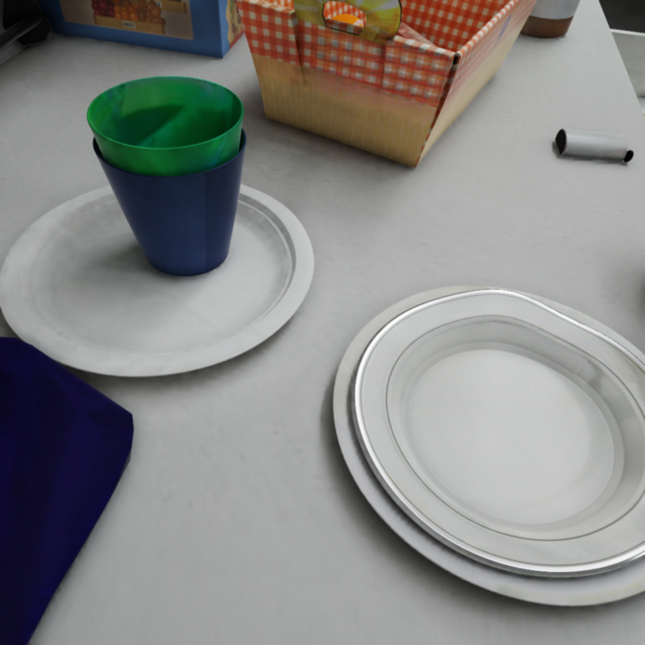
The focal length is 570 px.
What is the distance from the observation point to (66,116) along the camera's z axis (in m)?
0.48

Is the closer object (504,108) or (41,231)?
(41,231)

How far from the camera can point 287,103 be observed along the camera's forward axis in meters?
0.47

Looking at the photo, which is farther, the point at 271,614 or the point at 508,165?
the point at 508,165

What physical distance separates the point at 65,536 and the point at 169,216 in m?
0.16

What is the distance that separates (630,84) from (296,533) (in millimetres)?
585

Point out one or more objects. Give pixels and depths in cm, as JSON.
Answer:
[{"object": "dark blue cup", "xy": [176, 208], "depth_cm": 29.8}, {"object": "green cup", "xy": [128, 122], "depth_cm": 32.4}, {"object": "small white cylinder", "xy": [571, 143], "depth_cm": 47.1}, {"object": "white plate", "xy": [483, 439], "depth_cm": 27.7}]

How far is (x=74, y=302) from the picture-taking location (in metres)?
0.33

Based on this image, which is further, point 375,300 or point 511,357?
point 375,300

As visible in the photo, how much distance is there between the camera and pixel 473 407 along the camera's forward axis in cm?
29.0

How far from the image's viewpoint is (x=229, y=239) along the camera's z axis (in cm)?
34.9

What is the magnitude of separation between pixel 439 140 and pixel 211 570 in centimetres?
38.9

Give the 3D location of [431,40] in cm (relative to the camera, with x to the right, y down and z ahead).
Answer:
(11.4, -29.7, 59.6)

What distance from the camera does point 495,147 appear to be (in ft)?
1.59

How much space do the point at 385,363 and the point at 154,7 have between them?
461 mm

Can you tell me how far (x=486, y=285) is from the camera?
0.36 metres

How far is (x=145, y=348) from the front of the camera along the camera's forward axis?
1.003 feet

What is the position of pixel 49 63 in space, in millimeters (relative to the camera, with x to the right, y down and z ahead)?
(-261, -247, 541)
